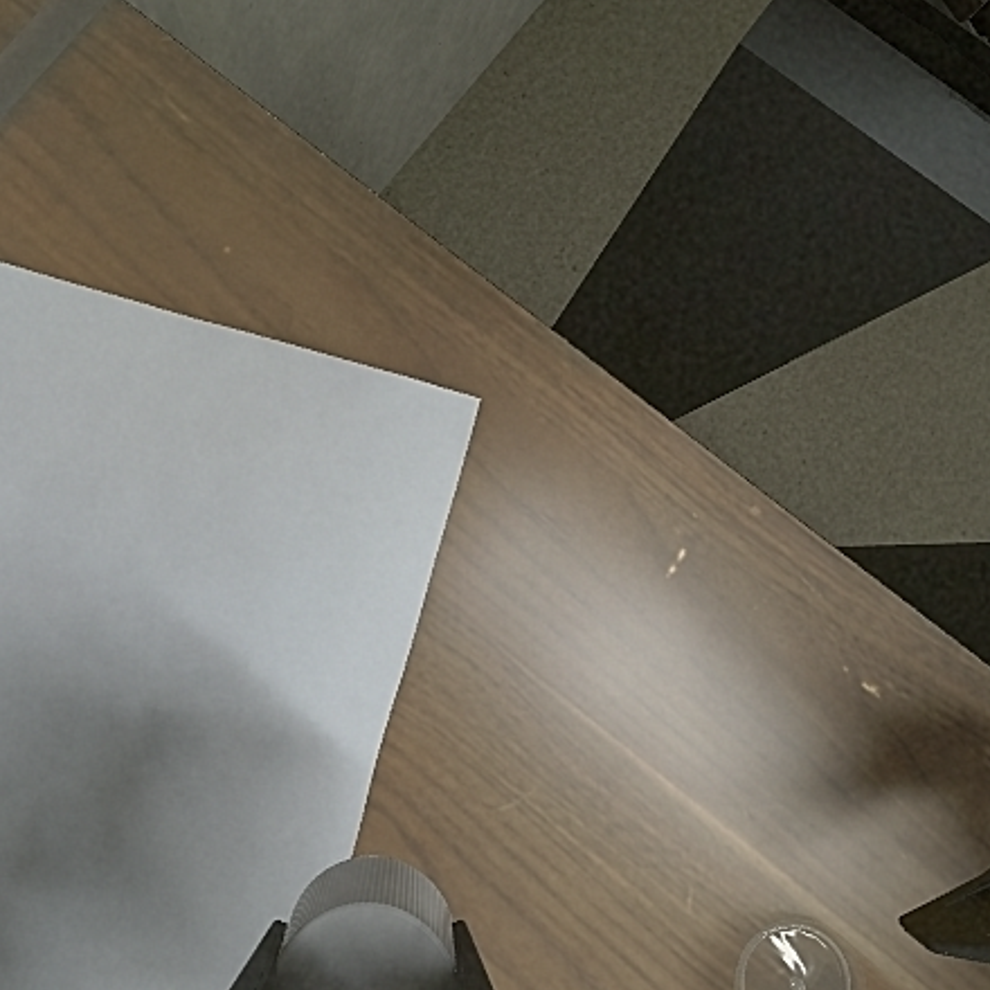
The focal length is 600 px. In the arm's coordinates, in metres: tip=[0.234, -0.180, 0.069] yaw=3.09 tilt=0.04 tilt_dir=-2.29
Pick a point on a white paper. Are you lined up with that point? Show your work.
White paper: at (104, 484)
Where the gripper would land: (385, 788)
Gap right in the picture ~ -0.103 m
Gap up in the picture ~ 0.109 m
Picture right, in the arm's axes = (cos(yaw), sin(yaw)) = (cos(3.09), sin(3.09)) = (-0.999, 0.052)
Picture up, in the arm's axes = (-sin(yaw), cos(yaw)) = (-0.052, -0.999)
Move = gap right * picture right + gap up * picture up = -0.103 * (-0.999, 0.052) + 0.109 * (-0.052, -0.999) = (0.097, -0.114) m
New position = tip + move = (0.234, -0.180) + (0.097, -0.114) = (0.331, -0.294) m
Length of the move = sqrt(0.097**2 + (-0.114)**2) = 0.150 m
Lined up (within 0.02 m)? 0.150 >= 0.02, so no
